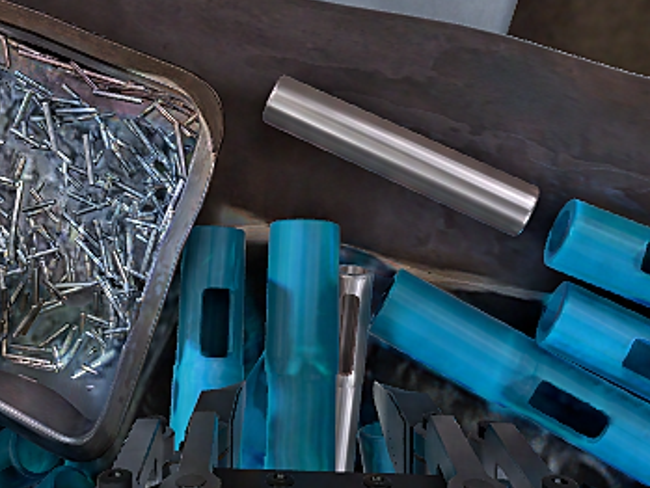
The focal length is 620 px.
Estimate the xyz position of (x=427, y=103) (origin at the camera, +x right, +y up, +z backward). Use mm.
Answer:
(42, 59, -259)

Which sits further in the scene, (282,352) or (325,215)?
(325,215)

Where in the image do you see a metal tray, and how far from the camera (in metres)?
(51, 418), 0.290 metres

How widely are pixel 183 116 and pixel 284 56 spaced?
51mm

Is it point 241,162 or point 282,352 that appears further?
point 241,162

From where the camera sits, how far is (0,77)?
10.52 inches

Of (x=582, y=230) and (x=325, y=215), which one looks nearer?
(x=582, y=230)

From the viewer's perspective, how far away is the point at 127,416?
28.5 centimetres

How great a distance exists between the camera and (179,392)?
0.254 meters

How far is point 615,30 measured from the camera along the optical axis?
0.778 metres

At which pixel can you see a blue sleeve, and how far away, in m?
(634,421), 0.246 m

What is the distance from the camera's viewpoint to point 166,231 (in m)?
0.250

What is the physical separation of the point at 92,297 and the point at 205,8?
5.74 inches

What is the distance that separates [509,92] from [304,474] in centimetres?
18.4

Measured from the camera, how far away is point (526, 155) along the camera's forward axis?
0.255 m

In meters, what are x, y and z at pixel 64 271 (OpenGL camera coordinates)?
(-0.124, -0.012, -0.291)

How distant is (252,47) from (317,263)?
101 mm

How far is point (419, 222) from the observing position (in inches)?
10.63

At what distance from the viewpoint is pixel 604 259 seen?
23.3 cm
